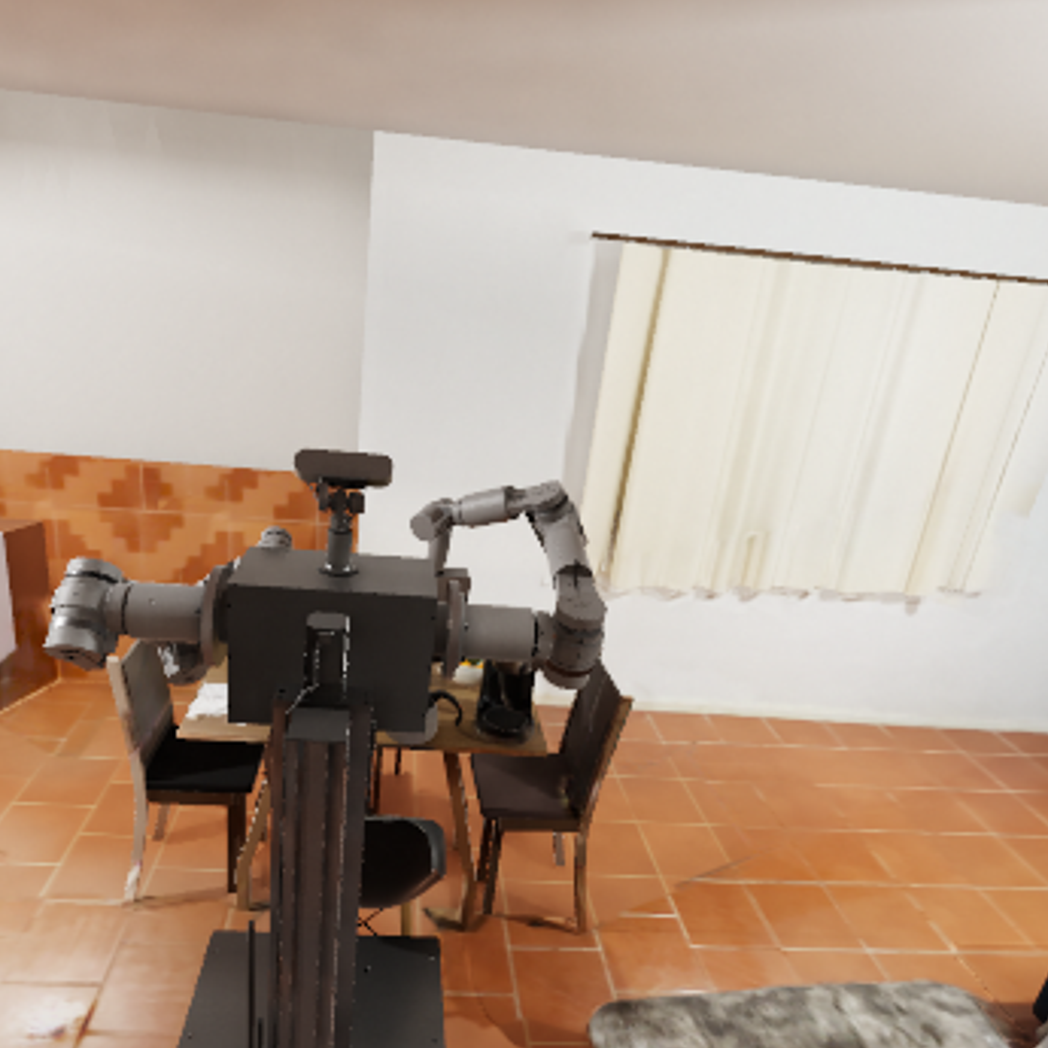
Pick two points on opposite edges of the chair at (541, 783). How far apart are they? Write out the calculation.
Real size ≈ 39.2 cm
Opposite edges: (470, 768), (598, 795)
Size in the image = √((598 - 470)² + (795 - 768)²) = 131 px
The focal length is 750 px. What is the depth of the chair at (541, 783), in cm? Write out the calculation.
Depth = focal length × real size / size in the image = 750 × 39.2 / 131 = 224.4 cm
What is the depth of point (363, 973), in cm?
161.8
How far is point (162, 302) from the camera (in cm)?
291.5
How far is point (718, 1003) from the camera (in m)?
2.092
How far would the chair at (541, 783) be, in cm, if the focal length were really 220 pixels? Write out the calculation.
Depth = focal length × real size / size in the image = 220 × 39.2 / 131 = 65.8 cm
